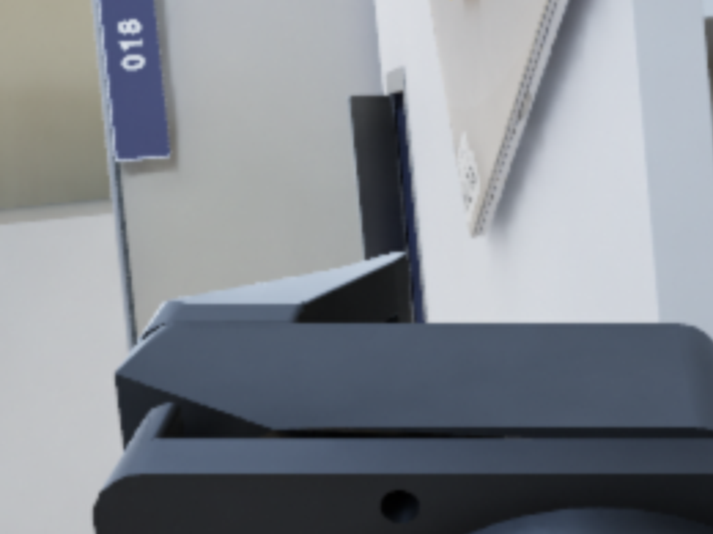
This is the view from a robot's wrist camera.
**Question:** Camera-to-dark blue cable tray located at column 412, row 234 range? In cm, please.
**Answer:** roughly 111.1 cm

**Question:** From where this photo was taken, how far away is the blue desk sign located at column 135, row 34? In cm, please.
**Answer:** roughly 114.2 cm

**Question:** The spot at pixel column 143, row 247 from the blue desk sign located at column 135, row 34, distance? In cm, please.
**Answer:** roughly 20.8 cm

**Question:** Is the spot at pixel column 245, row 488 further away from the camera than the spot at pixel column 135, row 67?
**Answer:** no

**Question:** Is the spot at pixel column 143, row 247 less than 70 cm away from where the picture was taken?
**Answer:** no

